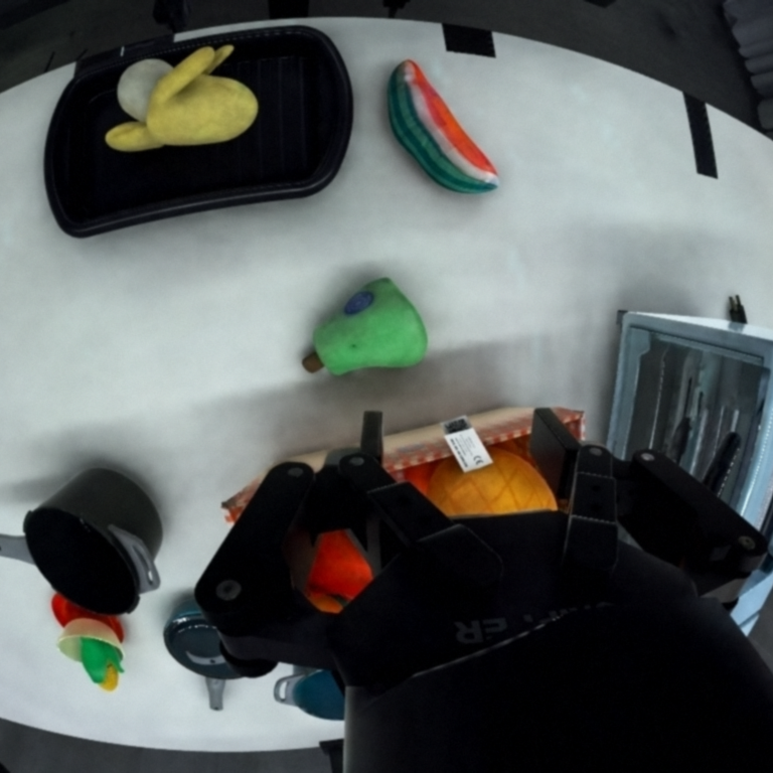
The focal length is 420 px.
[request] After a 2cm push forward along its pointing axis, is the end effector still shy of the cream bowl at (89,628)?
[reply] Yes
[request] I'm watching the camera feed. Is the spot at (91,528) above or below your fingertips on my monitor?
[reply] Below
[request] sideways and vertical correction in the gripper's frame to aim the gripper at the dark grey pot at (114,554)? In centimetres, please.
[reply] 30.9 to the left; 19.2 down
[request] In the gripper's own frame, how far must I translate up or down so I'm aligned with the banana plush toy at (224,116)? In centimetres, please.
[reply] 16.3 up
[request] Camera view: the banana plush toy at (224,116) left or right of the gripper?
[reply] left
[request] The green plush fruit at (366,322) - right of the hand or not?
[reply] No
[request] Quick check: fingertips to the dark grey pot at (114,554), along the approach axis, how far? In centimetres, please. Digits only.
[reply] 9.6
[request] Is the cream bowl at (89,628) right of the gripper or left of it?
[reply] left
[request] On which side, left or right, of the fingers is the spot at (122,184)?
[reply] left
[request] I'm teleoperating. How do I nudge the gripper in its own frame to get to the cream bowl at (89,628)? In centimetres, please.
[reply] 35.6 to the left; 26.7 down; 4.5 forward
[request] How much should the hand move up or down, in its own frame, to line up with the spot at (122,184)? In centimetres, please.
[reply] 14.1 up
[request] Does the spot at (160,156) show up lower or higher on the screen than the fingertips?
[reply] Higher
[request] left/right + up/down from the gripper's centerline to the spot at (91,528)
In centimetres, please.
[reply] 33.0 to the left; 16.4 down
